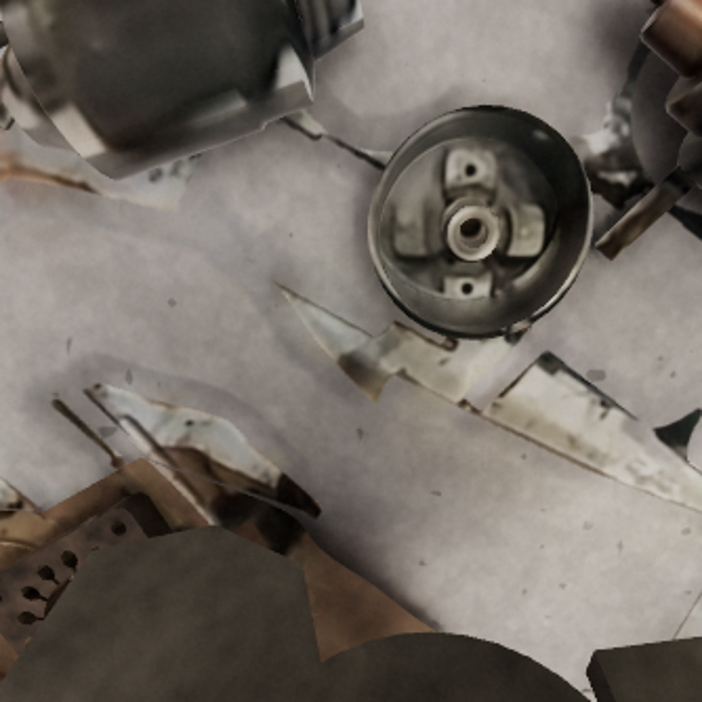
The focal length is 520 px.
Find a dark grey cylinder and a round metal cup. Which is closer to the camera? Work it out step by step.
Dark grey cylinder: pixel (95, 38), depth ≈ 12.9 cm
Round metal cup: pixel (446, 194), depth ≈ 18.2 cm
Depths: 12.9 < 18.2
Closer to the camera: dark grey cylinder
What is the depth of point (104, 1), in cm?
12.8
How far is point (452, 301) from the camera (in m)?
0.189
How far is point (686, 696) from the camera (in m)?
0.091
